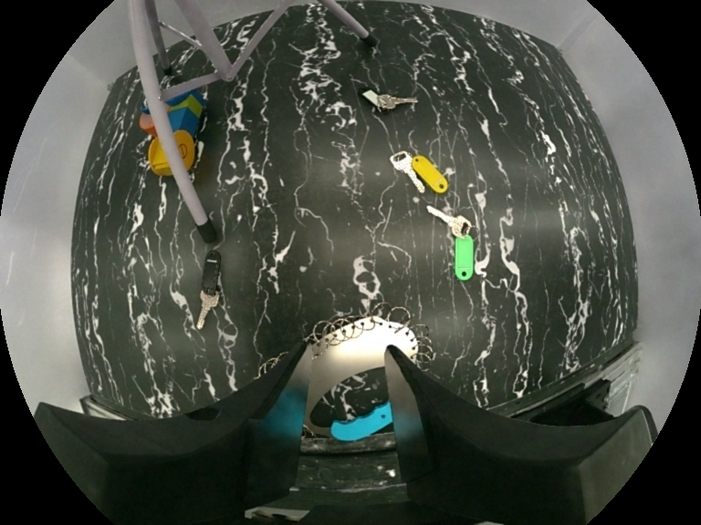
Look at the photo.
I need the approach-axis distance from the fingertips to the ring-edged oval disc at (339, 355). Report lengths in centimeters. 5.0
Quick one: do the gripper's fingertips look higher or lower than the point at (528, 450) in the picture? higher
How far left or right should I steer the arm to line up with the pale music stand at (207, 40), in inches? left 5.8
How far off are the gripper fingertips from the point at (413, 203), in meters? 0.176
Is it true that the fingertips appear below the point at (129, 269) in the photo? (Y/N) Y
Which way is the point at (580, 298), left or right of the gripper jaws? right
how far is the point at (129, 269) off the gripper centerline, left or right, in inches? left 11.9
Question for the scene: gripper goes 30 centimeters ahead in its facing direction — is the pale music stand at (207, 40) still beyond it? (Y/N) N
